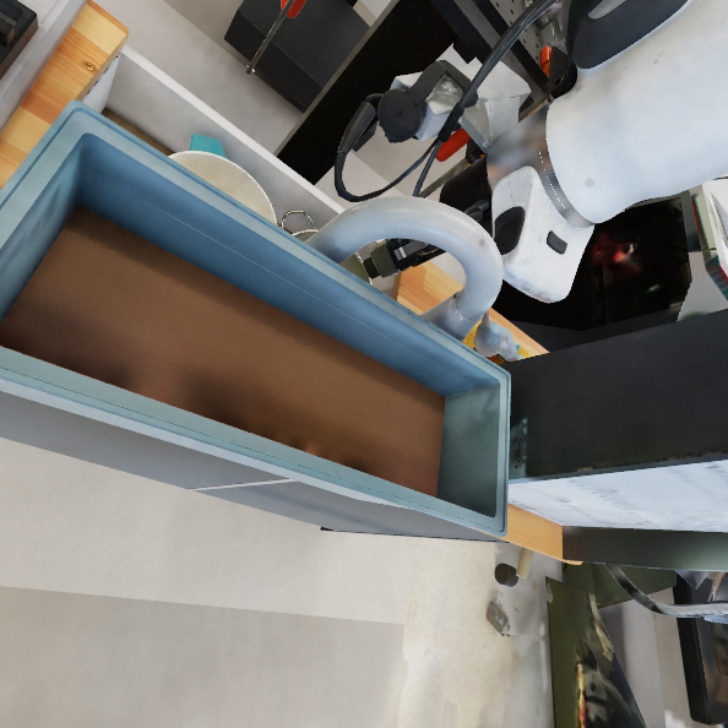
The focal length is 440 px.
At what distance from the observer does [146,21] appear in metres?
1.04

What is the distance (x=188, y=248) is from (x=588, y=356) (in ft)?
0.80

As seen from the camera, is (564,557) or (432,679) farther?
(432,679)

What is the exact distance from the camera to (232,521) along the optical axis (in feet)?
2.91

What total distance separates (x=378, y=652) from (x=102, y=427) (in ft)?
2.91

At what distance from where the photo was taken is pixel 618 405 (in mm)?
251

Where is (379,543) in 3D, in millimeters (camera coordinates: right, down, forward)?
(38, 449, 1101)

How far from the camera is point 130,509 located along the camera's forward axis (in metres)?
0.78

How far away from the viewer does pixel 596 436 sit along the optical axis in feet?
0.83

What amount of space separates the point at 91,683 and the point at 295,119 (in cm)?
137.6

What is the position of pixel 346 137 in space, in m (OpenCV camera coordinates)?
(-0.011, -0.135, 0.259)

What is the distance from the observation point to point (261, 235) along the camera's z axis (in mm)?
191

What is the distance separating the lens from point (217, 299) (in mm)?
215

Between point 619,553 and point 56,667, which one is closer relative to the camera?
point 619,553

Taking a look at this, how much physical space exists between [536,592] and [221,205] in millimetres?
1635

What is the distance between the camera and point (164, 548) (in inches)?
31.48

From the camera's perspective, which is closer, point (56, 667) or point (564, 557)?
point (564, 557)
